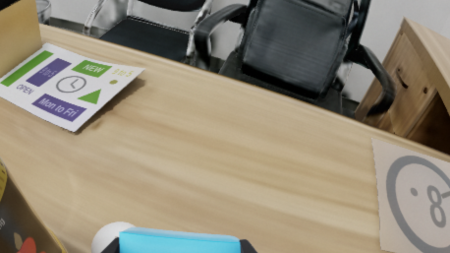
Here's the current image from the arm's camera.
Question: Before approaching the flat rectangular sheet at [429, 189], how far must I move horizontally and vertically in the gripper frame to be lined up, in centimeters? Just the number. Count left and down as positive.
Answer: -33.8, 13.4

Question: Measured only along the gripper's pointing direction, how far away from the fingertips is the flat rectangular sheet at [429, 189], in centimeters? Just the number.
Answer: 17.4

